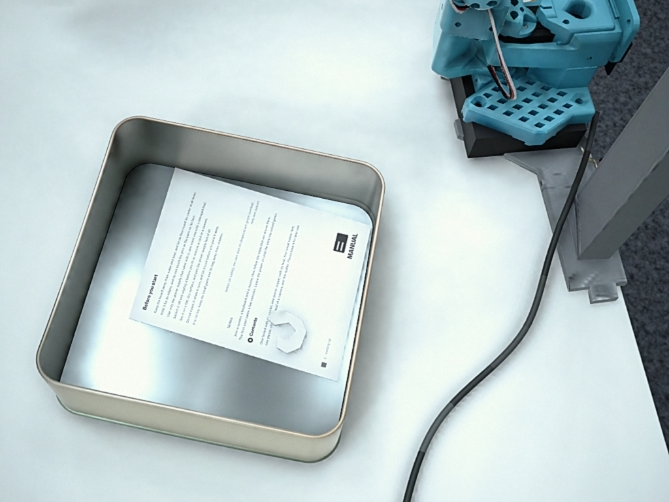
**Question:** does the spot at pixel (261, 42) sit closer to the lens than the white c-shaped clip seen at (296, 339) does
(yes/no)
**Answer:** No.

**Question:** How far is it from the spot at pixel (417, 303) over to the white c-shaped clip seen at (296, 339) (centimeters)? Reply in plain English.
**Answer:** Somewhere around 8.4 centimetres.

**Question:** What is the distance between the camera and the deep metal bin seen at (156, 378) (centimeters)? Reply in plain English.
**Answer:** Around 52.5 centimetres.

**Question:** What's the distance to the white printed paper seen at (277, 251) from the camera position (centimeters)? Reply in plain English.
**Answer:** It's roughly 56.2 centimetres from the lens.

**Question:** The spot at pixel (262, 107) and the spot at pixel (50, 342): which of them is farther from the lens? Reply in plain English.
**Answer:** Looks like the spot at pixel (262, 107).

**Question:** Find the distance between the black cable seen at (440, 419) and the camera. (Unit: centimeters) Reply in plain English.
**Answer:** The black cable seen at (440, 419) sits about 52.4 centimetres away.

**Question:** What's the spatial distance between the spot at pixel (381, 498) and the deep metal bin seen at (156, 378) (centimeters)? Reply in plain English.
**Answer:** About 15.2 centimetres apart.

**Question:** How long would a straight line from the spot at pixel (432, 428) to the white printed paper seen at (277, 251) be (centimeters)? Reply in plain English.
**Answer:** Roughly 14.8 centimetres.

